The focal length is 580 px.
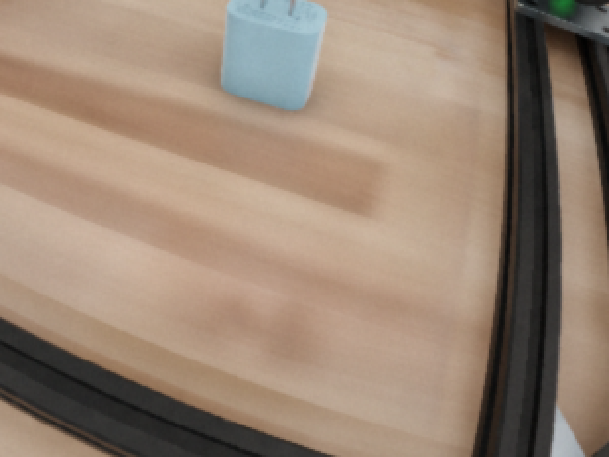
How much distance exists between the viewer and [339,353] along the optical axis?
19.4 cm

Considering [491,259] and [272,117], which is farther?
[272,117]

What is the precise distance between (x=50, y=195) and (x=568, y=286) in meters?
0.214

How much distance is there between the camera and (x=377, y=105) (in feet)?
0.905

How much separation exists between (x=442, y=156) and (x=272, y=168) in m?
0.080

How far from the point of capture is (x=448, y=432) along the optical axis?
0.182 m

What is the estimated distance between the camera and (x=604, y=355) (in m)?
0.208

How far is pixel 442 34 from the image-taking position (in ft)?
1.072

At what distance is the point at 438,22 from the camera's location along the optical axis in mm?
335

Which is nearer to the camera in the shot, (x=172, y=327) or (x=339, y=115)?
(x=172, y=327)

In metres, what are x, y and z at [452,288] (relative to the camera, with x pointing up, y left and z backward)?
(-0.024, -0.057, -0.217)

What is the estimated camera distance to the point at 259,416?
0.176 m

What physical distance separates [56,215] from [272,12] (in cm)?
12.4

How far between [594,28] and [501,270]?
19.8 centimetres

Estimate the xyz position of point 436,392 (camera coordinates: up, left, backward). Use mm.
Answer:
(-57, -45, -190)

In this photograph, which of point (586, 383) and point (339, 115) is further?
point (339, 115)

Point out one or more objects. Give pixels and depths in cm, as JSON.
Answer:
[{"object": "light blue usb charger plug", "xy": [286, 38], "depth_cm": 23.1}]

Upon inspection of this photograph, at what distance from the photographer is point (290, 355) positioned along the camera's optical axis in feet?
0.626
